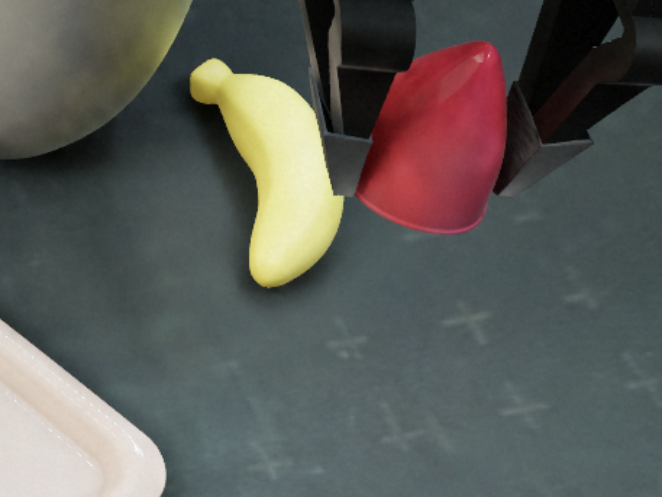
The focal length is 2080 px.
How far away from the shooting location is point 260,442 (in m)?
0.669

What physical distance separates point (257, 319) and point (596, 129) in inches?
7.30

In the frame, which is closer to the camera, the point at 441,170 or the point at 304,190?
the point at 441,170

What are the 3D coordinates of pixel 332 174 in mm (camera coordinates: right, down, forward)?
(0, -19, 534)

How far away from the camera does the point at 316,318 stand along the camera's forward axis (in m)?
0.710

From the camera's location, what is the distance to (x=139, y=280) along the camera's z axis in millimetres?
699

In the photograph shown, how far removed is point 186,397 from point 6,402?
60 mm

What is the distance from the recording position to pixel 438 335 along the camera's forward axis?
721 mm

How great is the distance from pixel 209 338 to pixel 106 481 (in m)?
0.074

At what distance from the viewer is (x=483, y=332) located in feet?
2.388

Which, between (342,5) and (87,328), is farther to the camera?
(87,328)

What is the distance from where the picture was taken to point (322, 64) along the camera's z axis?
1.725 ft

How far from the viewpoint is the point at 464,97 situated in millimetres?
526

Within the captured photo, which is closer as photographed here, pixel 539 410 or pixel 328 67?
pixel 328 67

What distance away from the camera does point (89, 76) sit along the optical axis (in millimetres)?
662

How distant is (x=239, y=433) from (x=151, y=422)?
2.9 centimetres

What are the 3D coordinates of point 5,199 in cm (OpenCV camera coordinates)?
(-11.1, -1.7, 70.5)
